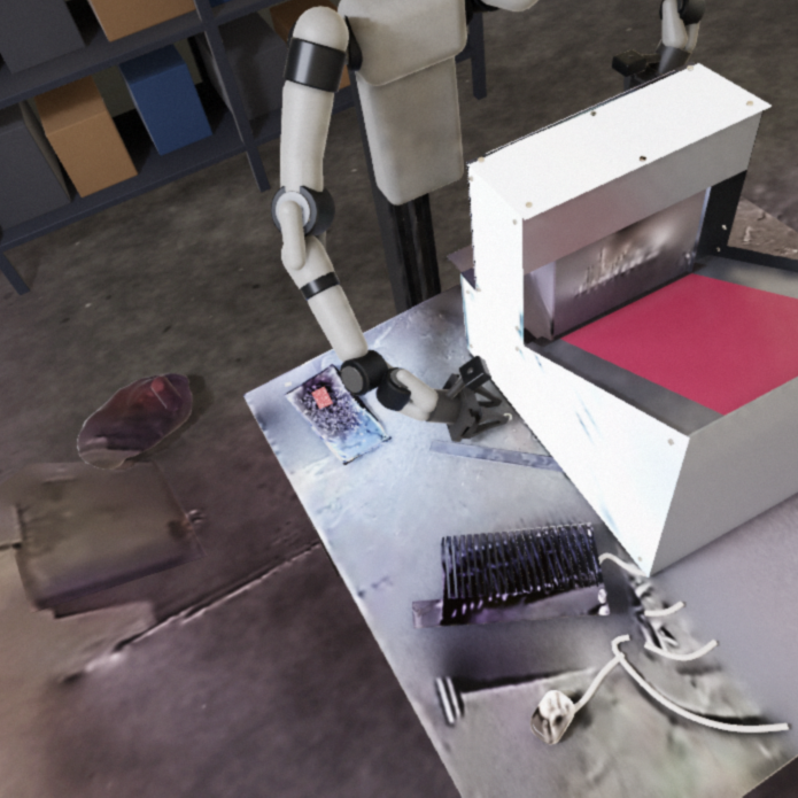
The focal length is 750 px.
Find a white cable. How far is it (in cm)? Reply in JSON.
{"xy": [720, 726], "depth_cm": 96.2}
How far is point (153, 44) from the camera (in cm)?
258.1
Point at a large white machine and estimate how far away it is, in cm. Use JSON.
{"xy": [610, 219], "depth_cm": 104.5}
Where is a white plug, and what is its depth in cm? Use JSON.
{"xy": [547, 728], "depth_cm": 97.8}
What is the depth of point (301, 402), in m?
1.40
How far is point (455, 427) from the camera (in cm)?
125.5
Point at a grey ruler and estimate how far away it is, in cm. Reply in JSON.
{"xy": [550, 462], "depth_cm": 124.7}
